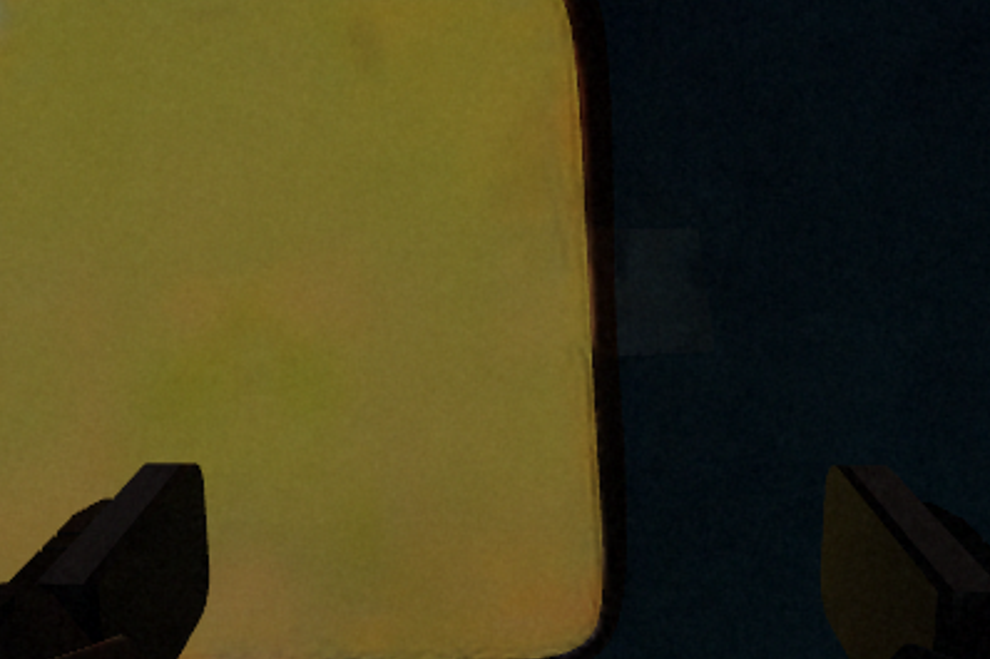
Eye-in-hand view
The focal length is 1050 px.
How far would my fingertips travel in a straight line to get to the yellow cloth at [130, 202]? [cm] Answer: 31.0
How much left-right adjustment before the fingers are lined up with the point at [963, 364]? [cm] Positive means right. Answer: +17.7
How much approach distance remains between the fingertips and the point at [963, 364]? [cm] Answer: 26.2
